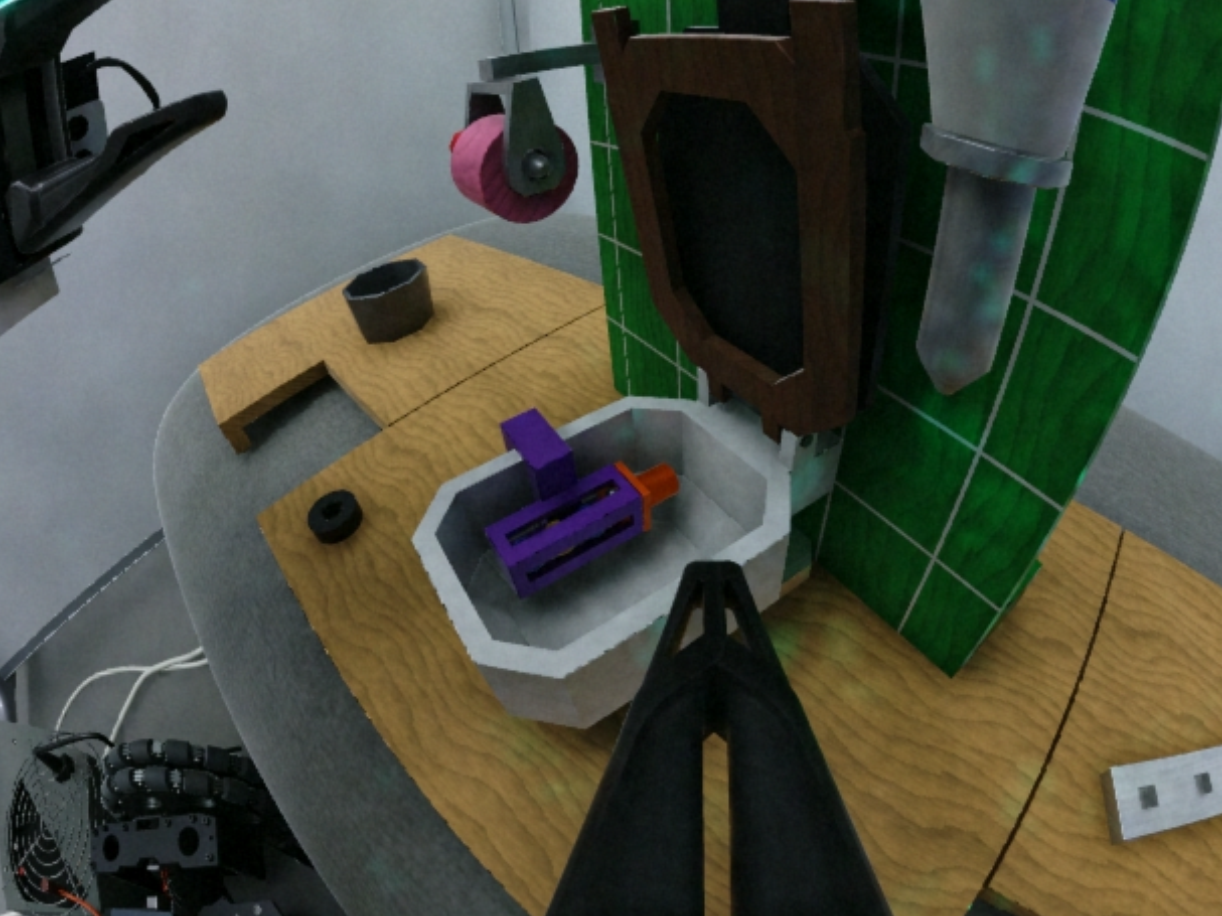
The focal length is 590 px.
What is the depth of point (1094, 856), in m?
0.117
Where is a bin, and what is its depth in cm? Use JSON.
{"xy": [401, 300], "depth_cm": 30.6}
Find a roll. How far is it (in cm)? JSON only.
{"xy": [466, 172], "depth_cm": 14.7}
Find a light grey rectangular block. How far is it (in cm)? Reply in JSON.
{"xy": [1172, 788], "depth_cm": 12.1}
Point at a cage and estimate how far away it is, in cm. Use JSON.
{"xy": [562, 504], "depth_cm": 15.9}
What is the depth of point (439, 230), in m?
0.750
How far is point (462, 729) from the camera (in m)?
0.155
